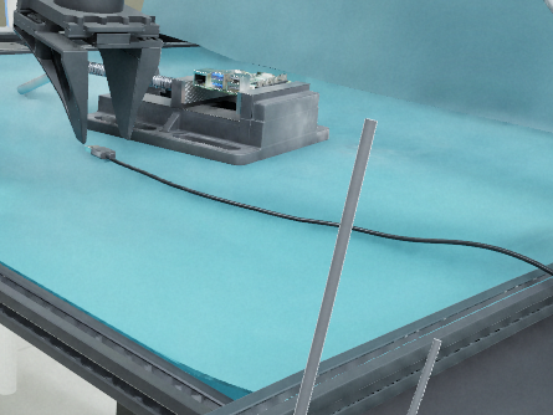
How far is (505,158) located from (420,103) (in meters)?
0.27

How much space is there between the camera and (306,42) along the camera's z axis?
4.140ft

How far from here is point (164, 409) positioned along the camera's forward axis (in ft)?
1.29

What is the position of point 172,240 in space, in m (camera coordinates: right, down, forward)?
(-0.066, 0.021, 0.563)

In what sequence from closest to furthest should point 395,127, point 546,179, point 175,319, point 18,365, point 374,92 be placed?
point 175,319, point 546,179, point 395,127, point 374,92, point 18,365

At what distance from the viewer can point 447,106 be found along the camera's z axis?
3.595 feet

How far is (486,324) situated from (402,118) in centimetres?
59.6

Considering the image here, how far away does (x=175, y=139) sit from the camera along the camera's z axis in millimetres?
782

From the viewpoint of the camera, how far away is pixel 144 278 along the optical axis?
498mm

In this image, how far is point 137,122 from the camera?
0.84 m

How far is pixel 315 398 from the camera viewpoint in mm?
354

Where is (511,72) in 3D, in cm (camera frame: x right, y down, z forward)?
(27.9, -16.0, 104.8)

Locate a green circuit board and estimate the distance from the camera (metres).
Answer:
(228, 77), 0.783 metres

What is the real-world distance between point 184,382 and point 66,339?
73 millimetres

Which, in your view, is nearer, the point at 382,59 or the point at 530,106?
the point at 530,106

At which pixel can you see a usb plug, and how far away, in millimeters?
[109,154], 730 millimeters

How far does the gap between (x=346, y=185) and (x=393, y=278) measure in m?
0.20

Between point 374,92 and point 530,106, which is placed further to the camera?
point 374,92

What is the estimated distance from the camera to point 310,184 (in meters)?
0.72
